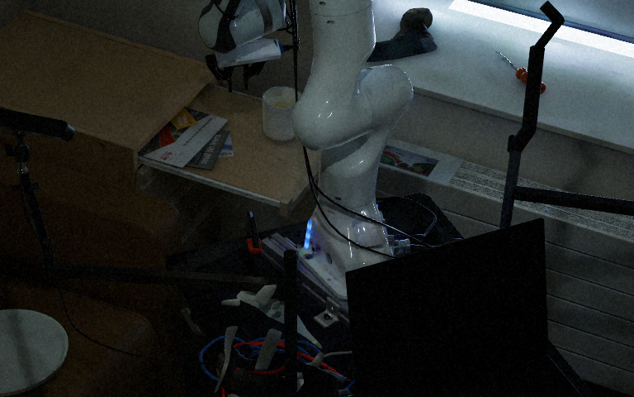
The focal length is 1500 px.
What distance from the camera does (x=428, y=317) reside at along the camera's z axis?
98.14 inches

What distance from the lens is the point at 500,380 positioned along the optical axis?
257.1 centimetres

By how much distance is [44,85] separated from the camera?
3.492 meters

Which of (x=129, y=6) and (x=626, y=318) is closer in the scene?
(x=626, y=318)

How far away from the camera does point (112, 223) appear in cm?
318.0

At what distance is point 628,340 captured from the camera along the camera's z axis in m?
3.476

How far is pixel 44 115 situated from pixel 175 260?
1.957 ft

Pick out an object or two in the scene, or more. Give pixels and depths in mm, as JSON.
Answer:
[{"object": "dark cloth", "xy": [404, 41], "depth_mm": 3614}, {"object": "dark rectangular packet", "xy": [205, 159], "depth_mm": 3344}, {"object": "white leaflet", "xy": [193, 138], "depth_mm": 3402}]

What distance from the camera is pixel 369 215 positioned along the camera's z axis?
2.828 m

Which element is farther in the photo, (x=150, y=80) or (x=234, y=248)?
(x=150, y=80)

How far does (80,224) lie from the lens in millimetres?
3225

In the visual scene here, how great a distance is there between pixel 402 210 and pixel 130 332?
643mm

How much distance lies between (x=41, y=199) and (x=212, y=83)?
574 millimetres

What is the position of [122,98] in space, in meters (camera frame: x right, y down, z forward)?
(-0.448, -0.231, 3.468)

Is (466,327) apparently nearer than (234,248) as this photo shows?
Yes

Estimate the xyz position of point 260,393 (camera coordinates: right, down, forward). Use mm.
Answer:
(-93, 320, 2478)

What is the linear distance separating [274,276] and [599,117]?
36.45 inches

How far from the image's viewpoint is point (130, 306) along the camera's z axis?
330.4 cm
